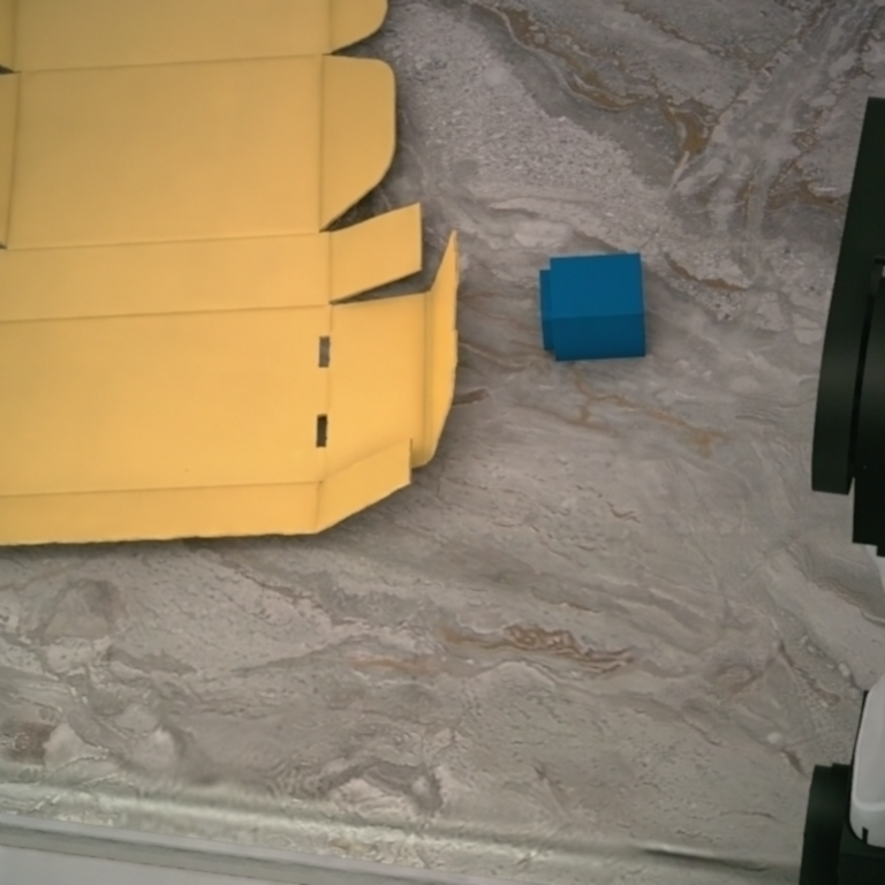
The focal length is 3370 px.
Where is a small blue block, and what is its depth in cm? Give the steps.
Position in the image: (594, 326)
Edge pixels: (589, 255), (595, 359)
Apparent size = √((595 - 589)² + (359 - 255)²) = 104 px
True size ≈ 4.4 cm
Distance from the camera = focal length · true size / apparent size = 3370 · 4.4 / 104 = 142.6 cm
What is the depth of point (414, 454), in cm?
138.0
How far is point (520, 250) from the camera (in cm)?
145.9
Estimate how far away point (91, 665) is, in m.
1.357
